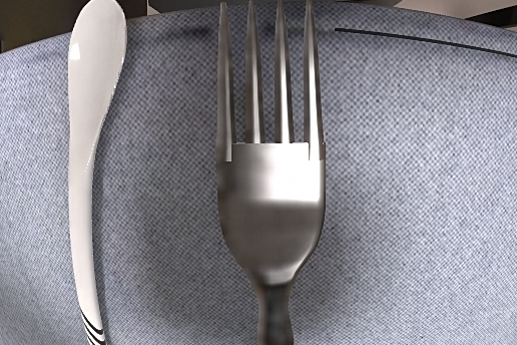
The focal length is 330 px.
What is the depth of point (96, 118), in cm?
9.8
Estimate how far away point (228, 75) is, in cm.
6.7
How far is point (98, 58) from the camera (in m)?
0.10
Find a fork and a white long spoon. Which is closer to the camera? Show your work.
Fork: pixel (282, 239), depth: about 7.4 cm
White long spoon: pixel (98, 37), depth: about 9.4 cm
Depths: 7.4 < 9.4
Closer to the camera: fork
